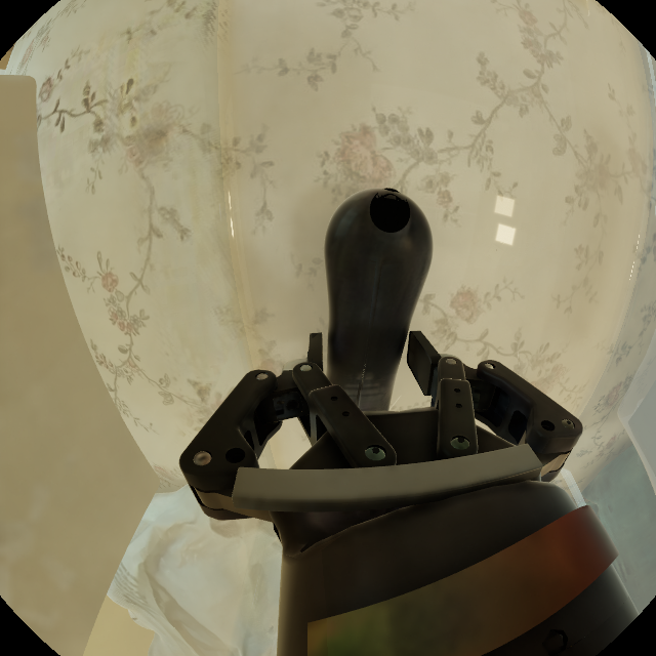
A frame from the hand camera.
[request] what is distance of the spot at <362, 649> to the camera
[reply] about 0.8 inches
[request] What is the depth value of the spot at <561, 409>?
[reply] about 3.3 inches
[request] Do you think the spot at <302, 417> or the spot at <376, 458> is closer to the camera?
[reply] the spot at <376, 458>
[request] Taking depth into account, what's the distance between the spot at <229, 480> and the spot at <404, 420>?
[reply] about 2.3 inches
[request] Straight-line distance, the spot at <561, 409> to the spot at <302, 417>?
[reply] about 4.3 inches
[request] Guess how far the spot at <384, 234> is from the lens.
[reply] about 4.4 inches
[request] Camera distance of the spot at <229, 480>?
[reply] about 2.8 inches
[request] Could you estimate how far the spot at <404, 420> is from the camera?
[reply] about 3.7 inches
